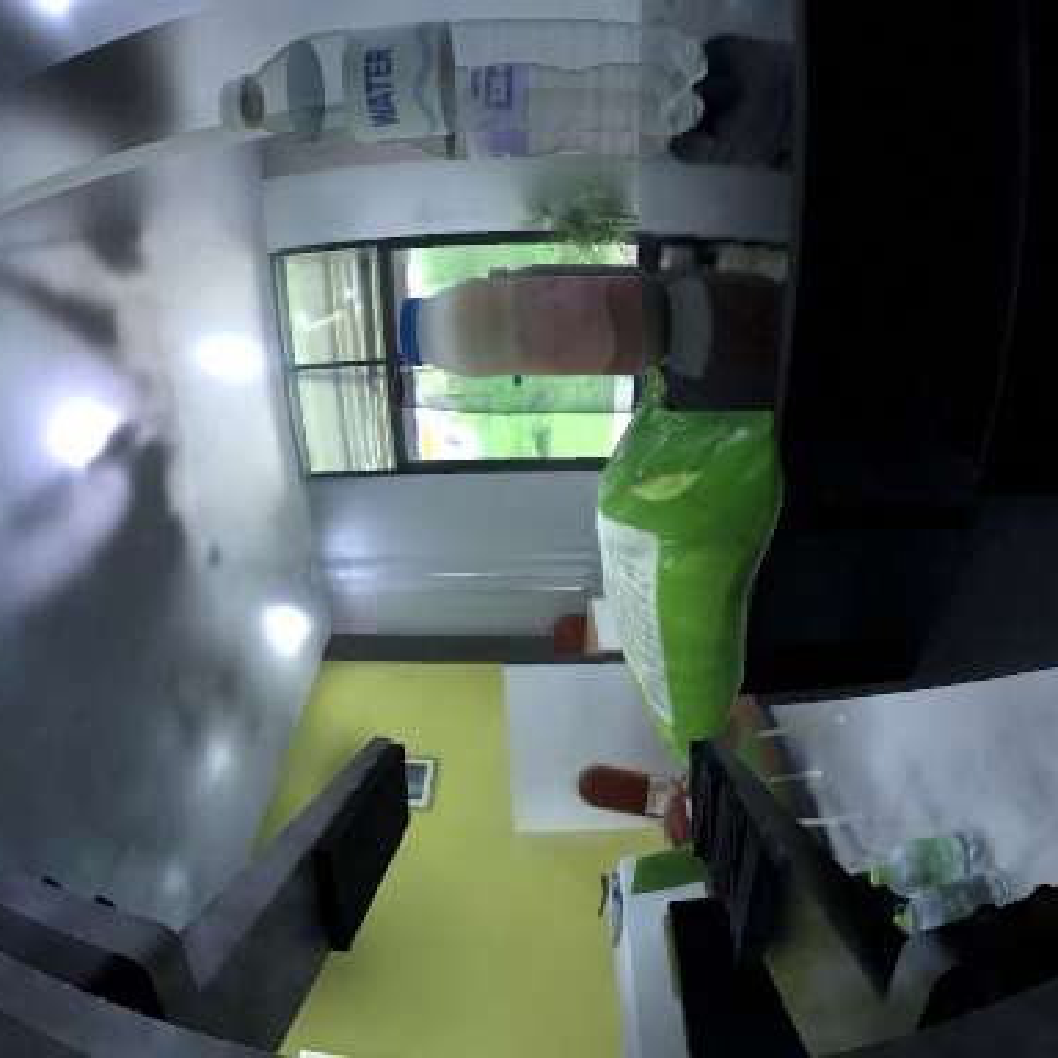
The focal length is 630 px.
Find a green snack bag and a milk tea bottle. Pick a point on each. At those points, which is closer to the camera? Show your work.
Green snack bag: at (662, 574), depth ≈ 18.8 cm
Milk tea bottle: at (574, 332), depth ≈ 35.0 cm
Compare the depths: 18.8 < 35.0
Answer: green snack bag
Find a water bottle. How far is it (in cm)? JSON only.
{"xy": [472, 84], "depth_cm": 23.1}
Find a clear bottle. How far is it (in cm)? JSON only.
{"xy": [968, 847], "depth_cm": 131.8}
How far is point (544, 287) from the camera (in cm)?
35.0
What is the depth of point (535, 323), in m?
0.348
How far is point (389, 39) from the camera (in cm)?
21.8
